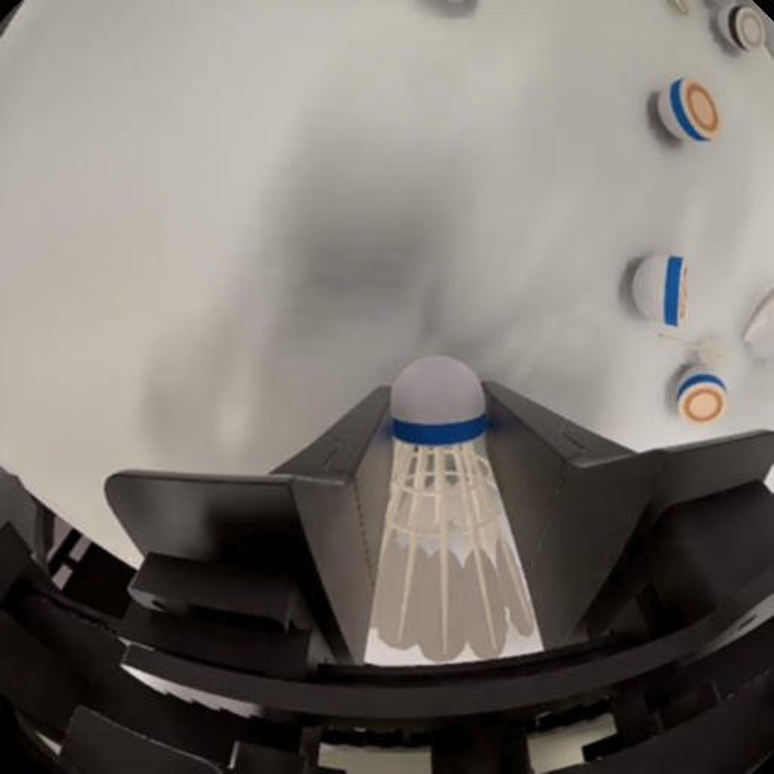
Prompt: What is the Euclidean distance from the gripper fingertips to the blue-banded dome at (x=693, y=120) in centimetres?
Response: Around 14.6 cm

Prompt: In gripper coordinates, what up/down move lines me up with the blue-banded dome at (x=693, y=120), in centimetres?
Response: Up by 10.6 cm

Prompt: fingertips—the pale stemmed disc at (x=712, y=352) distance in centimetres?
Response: Around 15.5 cm

